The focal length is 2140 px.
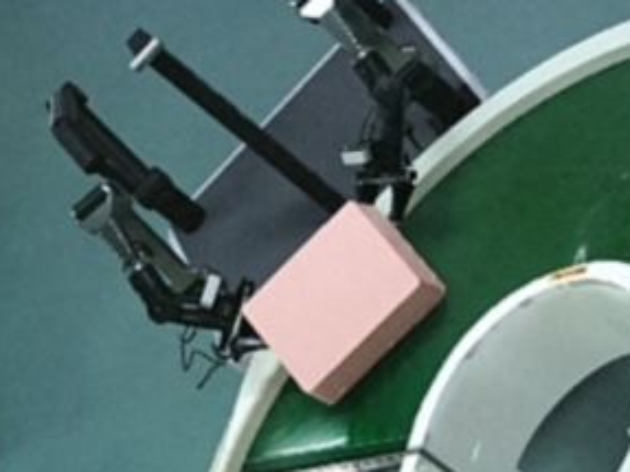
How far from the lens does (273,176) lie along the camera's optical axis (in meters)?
4.640

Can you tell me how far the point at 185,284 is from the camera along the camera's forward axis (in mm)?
4255

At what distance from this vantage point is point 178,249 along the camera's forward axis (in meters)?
4.759

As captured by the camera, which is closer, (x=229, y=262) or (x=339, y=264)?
(x=339, y=264)

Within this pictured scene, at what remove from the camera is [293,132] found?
15.384 feet

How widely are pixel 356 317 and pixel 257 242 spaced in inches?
29.73

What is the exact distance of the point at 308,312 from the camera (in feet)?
12.629

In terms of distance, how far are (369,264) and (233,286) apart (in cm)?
72.9

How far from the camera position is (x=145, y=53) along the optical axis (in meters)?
4.015

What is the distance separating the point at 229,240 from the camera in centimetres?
461.7

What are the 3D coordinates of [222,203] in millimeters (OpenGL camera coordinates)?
(-203, 72, -4733)

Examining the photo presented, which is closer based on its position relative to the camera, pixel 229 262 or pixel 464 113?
pixel 464 113

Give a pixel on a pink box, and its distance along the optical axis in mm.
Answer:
(350, 273), 3828 mm

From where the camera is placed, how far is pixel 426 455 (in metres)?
3.595

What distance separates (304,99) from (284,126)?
73 millimetres

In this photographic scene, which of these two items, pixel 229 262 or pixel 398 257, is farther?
pixel 229 262

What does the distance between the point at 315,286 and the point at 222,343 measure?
9.76 inches

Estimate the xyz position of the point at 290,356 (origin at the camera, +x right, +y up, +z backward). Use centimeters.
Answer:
(-4.4, -21.7, -384.8)
